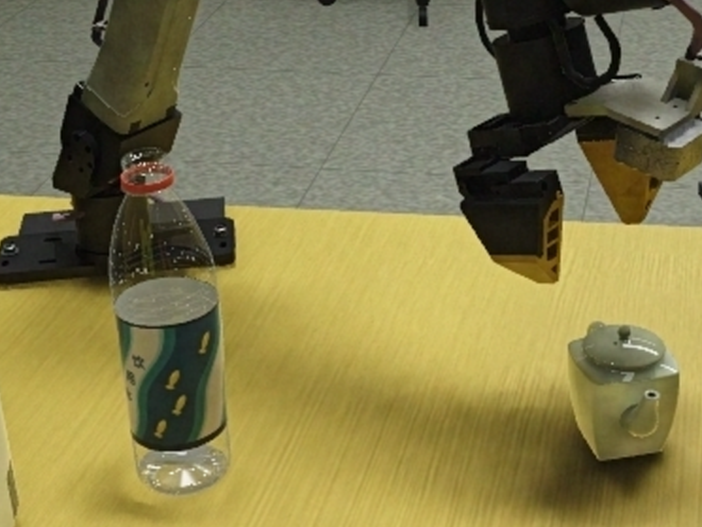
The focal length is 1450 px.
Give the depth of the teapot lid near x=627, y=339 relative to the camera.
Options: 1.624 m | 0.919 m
0.919 m
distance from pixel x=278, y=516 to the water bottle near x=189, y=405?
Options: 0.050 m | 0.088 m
0.088 m
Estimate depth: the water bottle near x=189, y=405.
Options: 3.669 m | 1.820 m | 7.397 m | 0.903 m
0.903 m
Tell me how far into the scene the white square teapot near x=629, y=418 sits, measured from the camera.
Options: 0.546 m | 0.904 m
0.904 m
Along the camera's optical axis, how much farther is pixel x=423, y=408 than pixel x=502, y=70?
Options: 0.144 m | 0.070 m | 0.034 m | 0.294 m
0.144 m
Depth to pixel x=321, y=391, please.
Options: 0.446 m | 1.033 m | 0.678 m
1.033 m
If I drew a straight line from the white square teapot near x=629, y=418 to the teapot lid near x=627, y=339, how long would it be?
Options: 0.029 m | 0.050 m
0.050 m
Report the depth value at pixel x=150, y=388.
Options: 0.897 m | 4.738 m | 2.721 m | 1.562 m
0.897 m
